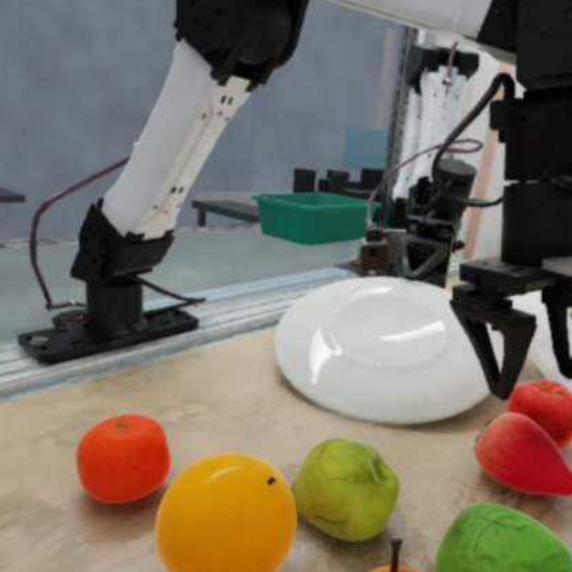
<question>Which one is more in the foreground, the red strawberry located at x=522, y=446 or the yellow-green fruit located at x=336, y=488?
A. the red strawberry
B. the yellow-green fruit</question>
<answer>B</answer>
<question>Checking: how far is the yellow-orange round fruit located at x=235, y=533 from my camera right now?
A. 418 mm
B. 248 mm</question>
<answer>B</answer>
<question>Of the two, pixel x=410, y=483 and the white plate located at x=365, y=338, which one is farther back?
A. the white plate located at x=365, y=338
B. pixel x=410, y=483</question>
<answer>A</answer>
